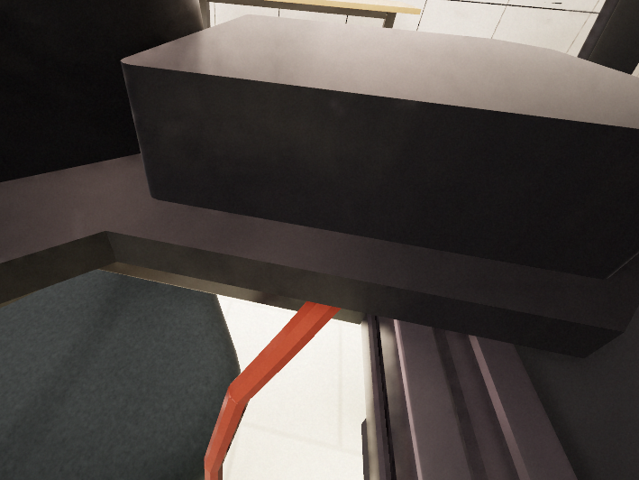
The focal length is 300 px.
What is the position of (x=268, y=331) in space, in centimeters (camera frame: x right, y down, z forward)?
(-16.5, 26.0, 89.5)

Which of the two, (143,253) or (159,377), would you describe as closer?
(143,253)

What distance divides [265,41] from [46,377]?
1.045 ft

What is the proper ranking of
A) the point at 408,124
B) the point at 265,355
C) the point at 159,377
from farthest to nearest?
1. the point at 159,377
2. the point at 265,355
3. the point at 408,124

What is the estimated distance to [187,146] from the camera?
0.046 meters

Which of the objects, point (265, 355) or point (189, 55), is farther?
point (265, 355)

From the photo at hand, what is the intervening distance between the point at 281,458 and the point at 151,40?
82.3cm

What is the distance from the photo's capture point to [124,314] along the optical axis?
11.01 inches

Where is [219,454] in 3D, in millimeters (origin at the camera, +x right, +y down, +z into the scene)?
(-29, 58, 86)

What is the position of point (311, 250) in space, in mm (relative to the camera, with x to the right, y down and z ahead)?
(-2, 1, 52)

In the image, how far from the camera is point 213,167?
48 mm

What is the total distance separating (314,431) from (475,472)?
812mm

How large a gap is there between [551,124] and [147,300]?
1.115 ft

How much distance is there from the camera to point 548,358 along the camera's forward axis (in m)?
0.089

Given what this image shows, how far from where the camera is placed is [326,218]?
0.055 meters

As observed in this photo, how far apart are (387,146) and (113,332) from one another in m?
0.320

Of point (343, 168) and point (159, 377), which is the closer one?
point (343, 168)

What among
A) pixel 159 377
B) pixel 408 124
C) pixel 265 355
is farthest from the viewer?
pixel 159 377

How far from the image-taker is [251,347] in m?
0.850

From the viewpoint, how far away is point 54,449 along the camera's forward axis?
0.660 feet

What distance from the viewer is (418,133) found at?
44mm

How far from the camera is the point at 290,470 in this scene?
0.689 meters

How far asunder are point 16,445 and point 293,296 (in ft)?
0.960
